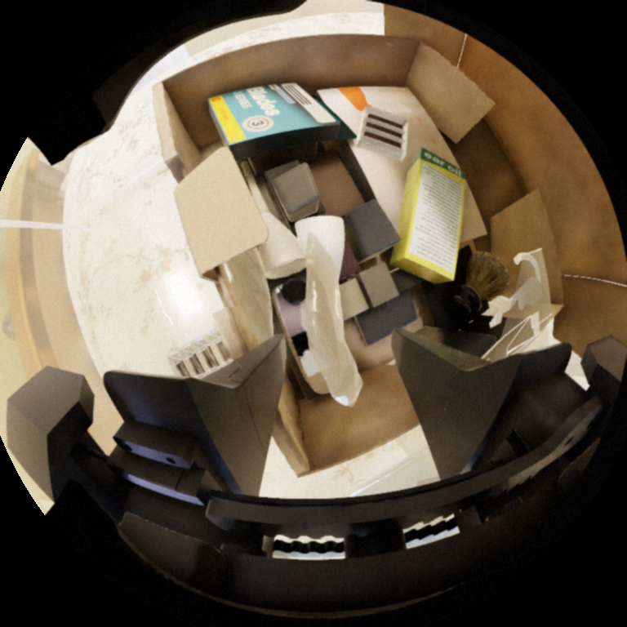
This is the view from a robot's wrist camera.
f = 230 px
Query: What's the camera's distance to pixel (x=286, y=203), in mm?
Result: 130
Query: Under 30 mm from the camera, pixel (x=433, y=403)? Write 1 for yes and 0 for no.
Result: 0
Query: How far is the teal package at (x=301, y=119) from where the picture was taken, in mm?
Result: 123
